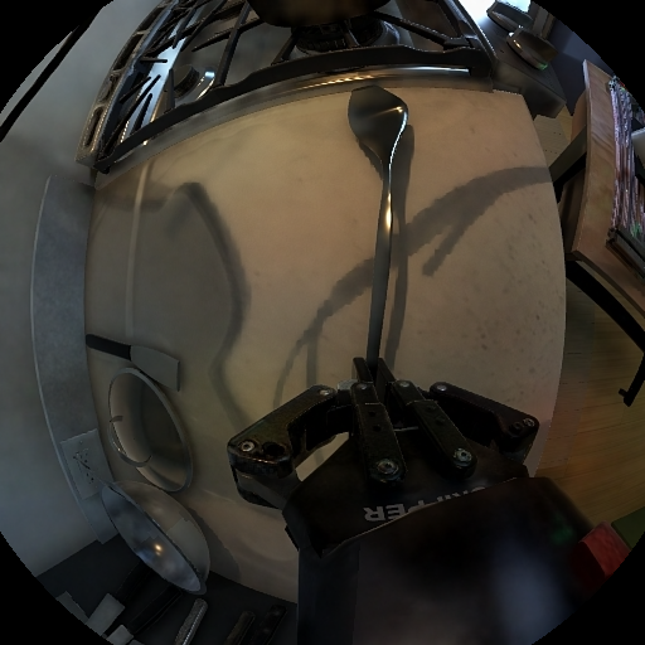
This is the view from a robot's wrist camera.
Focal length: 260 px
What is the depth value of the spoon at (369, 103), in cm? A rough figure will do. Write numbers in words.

Sixteen centimetres

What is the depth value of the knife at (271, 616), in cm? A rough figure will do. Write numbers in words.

Twenty centimetres

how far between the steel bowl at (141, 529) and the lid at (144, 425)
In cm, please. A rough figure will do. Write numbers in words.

Twenty-four centimetres

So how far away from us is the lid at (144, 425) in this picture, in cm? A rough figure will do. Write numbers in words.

Twenty-five centimetres

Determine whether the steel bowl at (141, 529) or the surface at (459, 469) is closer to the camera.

The surface at (459, 469)

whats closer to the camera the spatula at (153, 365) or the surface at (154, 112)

The spatula at (153, 365)

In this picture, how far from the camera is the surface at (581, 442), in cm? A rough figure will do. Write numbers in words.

Eighty centimetres

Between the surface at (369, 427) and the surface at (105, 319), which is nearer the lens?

The surface at (369, 427)

